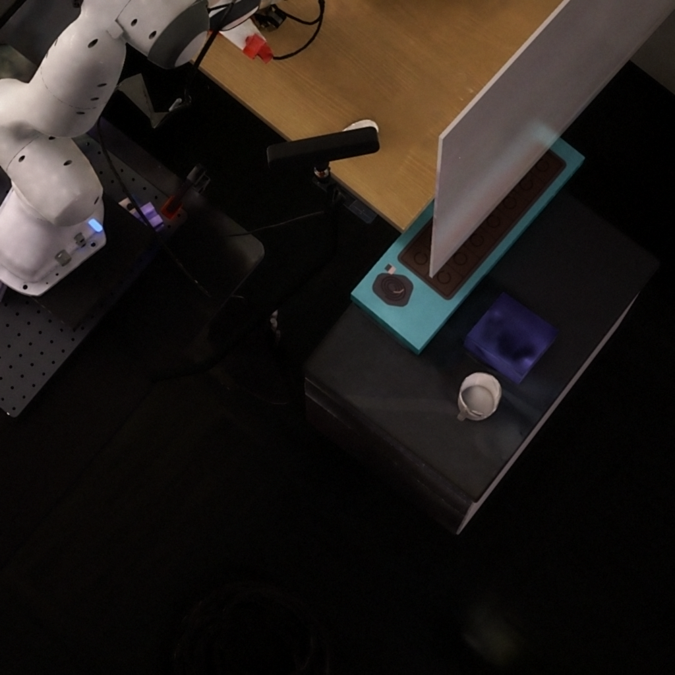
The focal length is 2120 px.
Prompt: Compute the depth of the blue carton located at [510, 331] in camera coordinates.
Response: 12.1 ft.

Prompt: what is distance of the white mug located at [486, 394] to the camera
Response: 12.2 ft.

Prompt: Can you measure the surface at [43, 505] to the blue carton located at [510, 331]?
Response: 2.8 ft.

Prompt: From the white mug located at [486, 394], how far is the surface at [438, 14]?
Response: 2.2 ft.

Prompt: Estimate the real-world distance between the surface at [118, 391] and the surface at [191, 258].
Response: 0.9 ft.

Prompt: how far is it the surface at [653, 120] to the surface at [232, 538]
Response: 4.1 ft.

